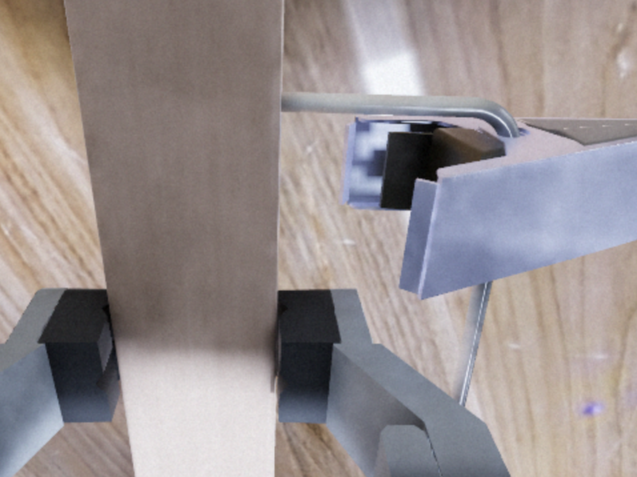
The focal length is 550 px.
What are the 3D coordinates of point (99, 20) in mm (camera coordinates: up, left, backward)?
(28, 28, -66)

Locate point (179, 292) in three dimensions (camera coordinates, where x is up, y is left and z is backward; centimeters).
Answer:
(-0.9, 2.3, -8.7)

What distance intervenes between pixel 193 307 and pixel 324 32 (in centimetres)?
11.4

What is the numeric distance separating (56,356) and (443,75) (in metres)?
0.146

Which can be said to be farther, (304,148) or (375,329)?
(375,329)

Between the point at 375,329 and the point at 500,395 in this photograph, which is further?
the point at 500,395

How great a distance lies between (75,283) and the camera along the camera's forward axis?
211 mm

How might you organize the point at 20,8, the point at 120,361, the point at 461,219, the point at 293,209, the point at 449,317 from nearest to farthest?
the point at 461,219 < the point at 120,361 < the point at 20,8 < the point at 293,209 < the point at 449,317

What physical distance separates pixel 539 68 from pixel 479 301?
11.9 cm

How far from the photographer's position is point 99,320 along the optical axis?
0.284 feet

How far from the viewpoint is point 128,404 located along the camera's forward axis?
99 mm

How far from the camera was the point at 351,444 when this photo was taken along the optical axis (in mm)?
89

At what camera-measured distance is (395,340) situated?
0.237m

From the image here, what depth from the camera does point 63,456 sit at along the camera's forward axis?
0.262 metres

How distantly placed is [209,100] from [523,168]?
0.134 feet

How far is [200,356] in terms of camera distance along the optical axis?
94 mm

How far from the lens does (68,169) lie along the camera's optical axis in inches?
7.33
